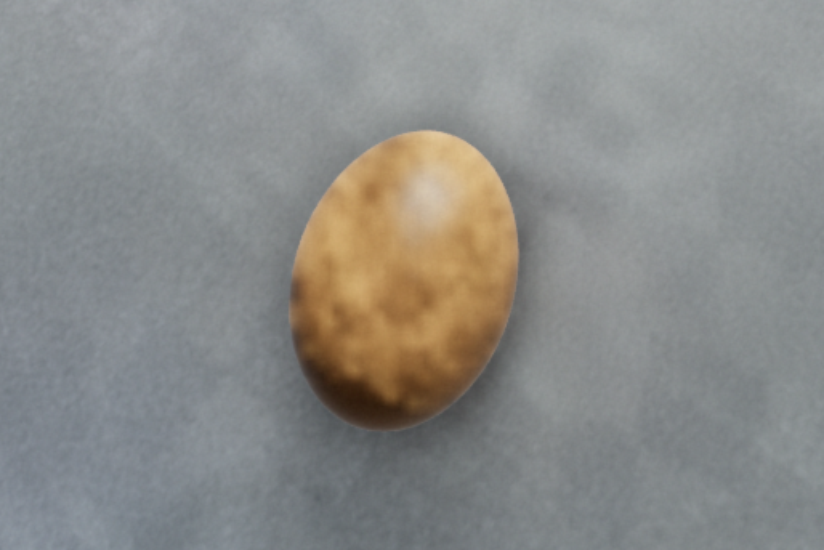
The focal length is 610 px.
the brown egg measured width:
41 millimetres
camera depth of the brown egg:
101 millimetres
